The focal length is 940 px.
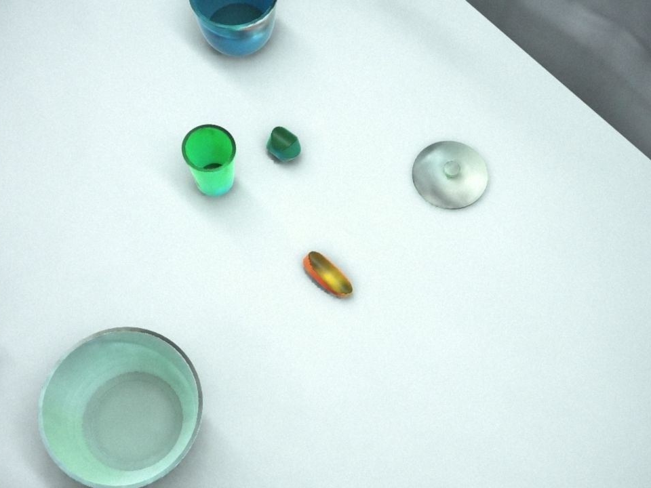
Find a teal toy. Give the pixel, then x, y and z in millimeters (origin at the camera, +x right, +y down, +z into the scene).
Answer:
(275, 143), at (-59, -118, 1105)

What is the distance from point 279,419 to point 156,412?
0.432 ft

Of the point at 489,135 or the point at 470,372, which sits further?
the point at 489,135

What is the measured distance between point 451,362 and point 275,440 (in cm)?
21.1

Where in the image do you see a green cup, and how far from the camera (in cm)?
[215, 154], 110.7 cm

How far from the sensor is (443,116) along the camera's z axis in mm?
1158

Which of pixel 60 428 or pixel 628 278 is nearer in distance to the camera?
pixel 60 428

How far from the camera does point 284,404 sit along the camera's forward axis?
1016 millimetres

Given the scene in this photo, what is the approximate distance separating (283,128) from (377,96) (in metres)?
0.133

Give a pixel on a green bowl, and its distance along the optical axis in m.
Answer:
(120, 383), 1.019 m

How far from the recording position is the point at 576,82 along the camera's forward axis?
139.2cm

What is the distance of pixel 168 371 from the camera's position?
100.5 cm

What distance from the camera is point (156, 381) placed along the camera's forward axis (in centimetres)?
101.8

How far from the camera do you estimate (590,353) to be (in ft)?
3.424

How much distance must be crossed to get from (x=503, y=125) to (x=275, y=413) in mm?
450

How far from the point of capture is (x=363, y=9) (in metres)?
1.217

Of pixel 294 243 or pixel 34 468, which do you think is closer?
pixel 34 468

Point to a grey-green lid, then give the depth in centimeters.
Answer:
[459,171], 110.7 centimeters

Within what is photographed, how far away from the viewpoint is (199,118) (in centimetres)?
115.0

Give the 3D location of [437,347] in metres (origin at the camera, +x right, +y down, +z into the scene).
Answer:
(0.125, 0.115, 1.044)

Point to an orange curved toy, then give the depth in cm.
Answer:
(336, 279), 105.3 cm

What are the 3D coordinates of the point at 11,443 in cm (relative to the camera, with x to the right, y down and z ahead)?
(-33.2, 21.1, 99.6)
